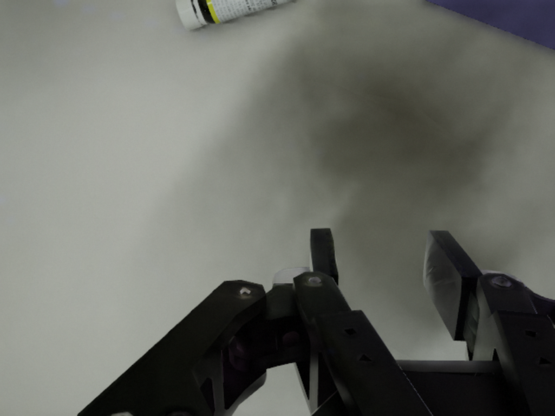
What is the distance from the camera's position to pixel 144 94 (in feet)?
1.001

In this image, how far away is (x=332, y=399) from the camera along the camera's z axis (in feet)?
0.299

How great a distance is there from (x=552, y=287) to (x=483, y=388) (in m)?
0.183

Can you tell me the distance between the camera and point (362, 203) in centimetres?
26.9

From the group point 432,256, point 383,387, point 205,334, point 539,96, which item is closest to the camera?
point 383,387

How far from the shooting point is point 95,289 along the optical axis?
0.291 meters

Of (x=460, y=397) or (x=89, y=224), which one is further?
(x=89, y=224)

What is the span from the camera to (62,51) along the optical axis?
0.322 m

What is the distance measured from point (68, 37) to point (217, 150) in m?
0.136

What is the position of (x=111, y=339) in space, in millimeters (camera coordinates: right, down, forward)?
(-100, 79, 285)

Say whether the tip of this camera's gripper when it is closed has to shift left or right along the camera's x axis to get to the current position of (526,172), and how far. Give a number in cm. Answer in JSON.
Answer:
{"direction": "right", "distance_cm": 9.8}

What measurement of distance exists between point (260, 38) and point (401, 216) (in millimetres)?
139

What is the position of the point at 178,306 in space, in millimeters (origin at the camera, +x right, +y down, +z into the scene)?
(-59, 58, 280)

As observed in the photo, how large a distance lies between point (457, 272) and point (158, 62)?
0.789 feet

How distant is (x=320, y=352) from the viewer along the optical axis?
0.336ft

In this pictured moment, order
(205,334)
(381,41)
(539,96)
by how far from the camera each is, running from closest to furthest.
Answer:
(205,334)
(539,96)
(381,41)

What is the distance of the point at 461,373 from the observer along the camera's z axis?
0.103 metres

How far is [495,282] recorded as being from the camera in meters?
0.126

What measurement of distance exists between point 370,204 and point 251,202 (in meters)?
0.069

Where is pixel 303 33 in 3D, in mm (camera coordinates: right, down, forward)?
(16, -107, 291)

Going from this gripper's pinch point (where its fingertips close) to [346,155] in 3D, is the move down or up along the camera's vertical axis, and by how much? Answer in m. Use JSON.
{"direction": "up", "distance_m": 0.047}

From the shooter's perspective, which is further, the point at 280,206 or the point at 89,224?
the point at 89,224

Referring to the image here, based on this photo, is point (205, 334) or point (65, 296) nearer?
point (205, 334)

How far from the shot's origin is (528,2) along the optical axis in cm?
26.6

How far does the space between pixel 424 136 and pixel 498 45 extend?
6.6cm

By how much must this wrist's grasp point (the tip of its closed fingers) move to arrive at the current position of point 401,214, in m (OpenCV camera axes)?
(0.033, -0.013, 0.090)

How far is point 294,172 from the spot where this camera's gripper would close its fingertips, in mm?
115
